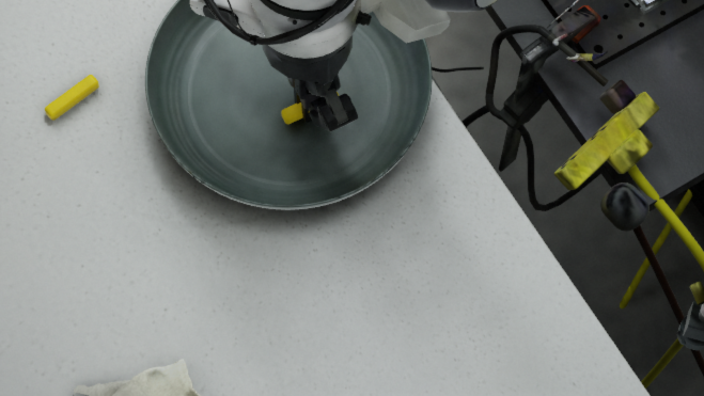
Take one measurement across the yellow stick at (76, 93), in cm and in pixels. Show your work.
Real size: about 5.3 cm
Edges: (47, 115), (96, 79)
Size in the image = sqrt((96 - 47)^2 + (115 - 79)^2) = 61 px
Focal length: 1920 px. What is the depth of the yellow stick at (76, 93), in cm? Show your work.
Depth = focal length * real size / size in the image = 1920 * 5.3 / 61 = 166.8 cm
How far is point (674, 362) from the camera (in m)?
2.525
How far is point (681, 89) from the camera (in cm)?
182.8
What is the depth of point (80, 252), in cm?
163.4
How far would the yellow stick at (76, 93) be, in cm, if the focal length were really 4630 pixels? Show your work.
Depth = focal length * real size / size in the image = 4630 * 5.3 / 61 = 402.3 cm
